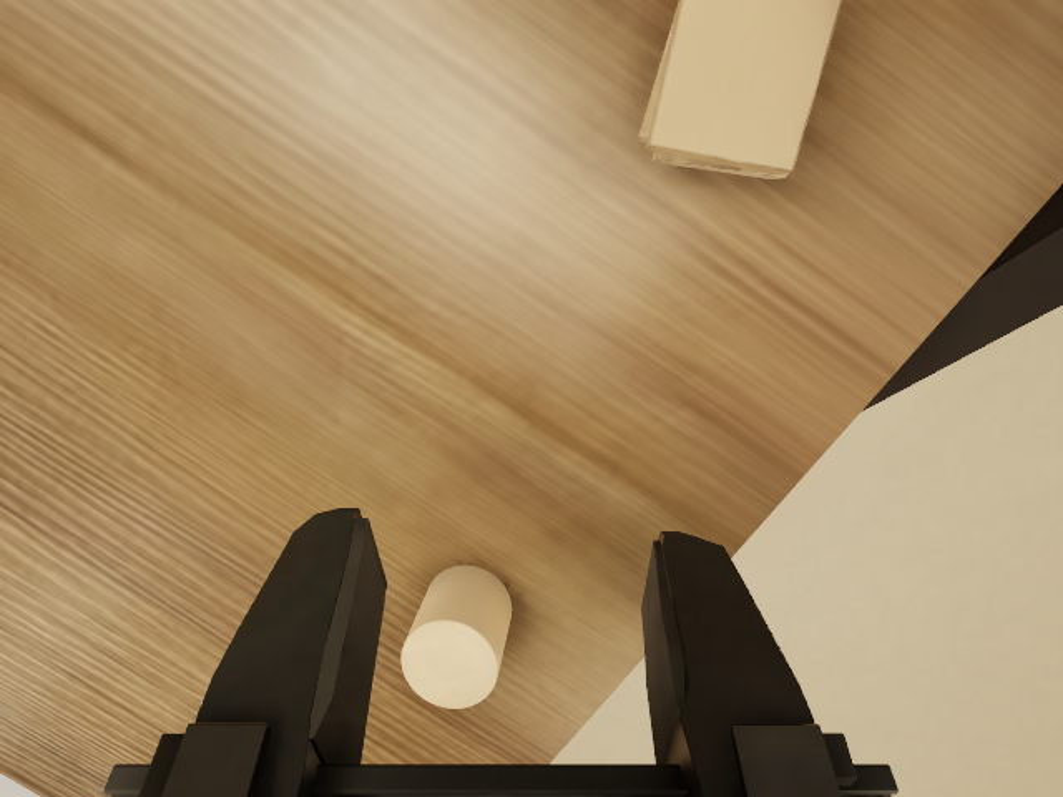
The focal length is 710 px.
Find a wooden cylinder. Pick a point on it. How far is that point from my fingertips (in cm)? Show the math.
Where the fingertips would meet: pixel (512, 541), depth ≈ 12.4 cm
Wooden cylinder: pixel (479, 623), depth ≈ 20.0 cm
Ahead = object depth - fingertip depth = 20.0 - 12.4 = 7.6 cm
Right of the fingertips ≈ -1.1 cm
Down from the fingertips ≈ 3.8 cm
Straight-line distance = sqrt(ahead^2 + right^2 + down^2) = sqrt(7.6^2 + (-1.1)^2 + 3.8^2) = 8.6 cm
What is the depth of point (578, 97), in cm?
18.3
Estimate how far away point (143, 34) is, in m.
0.190
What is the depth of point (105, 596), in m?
0.244
